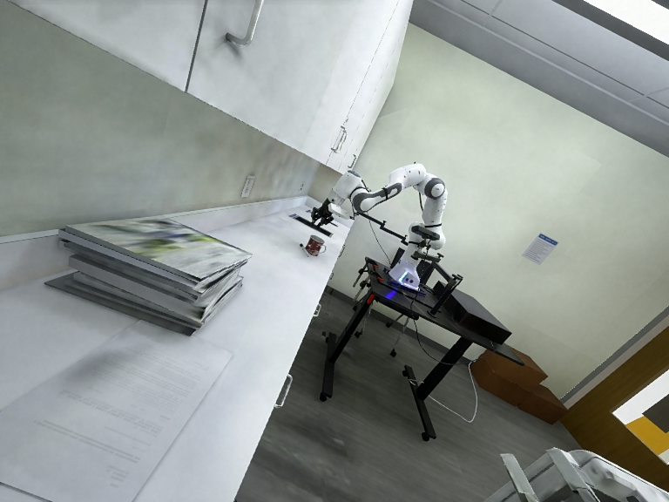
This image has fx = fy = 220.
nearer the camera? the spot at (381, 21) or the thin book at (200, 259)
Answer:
thin book at (200, 259)
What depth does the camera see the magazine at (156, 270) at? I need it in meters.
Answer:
0.482
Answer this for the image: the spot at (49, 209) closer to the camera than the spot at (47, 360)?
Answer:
Nope.
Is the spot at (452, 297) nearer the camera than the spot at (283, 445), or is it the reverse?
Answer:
spot at (283, 445)
